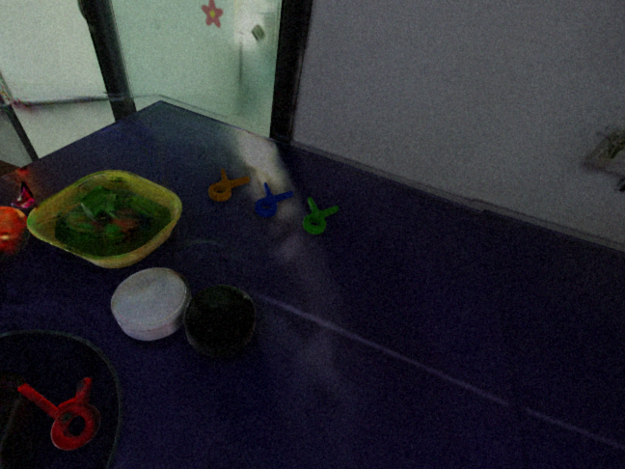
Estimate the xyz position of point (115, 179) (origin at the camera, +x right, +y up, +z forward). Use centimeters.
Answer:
(-51.2, 14.1, 73.0)

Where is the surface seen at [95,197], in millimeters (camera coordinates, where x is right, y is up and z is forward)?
(-488, 82, 631)

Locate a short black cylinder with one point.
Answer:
[215,333]

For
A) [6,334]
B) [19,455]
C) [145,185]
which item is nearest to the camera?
[19,455]

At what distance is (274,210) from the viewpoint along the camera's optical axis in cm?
85.5

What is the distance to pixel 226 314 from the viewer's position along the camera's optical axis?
569 mm

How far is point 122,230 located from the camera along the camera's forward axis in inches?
24.48

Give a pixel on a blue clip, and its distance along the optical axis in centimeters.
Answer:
(271, 211), 84.8 centimeters

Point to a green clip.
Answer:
(310, 228)

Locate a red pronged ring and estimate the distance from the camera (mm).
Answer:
(93,414), 416 mm

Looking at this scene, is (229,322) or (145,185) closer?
(229,322)

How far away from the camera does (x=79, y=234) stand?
598 mm

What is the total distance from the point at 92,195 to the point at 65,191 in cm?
7.4

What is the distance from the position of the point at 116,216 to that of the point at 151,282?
17.2 cm

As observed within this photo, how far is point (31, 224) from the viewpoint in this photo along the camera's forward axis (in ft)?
1.837

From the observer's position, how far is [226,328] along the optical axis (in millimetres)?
549

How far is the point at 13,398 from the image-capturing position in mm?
411

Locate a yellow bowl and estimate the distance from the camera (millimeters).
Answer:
(114, 179), 731 millimeters

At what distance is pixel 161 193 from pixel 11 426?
0.501 meters

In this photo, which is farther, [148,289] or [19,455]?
[148,289]

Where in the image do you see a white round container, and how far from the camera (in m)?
(155, 289), 0.572 m

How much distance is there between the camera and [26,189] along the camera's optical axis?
0.607 m

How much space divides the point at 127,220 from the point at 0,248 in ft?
0.850
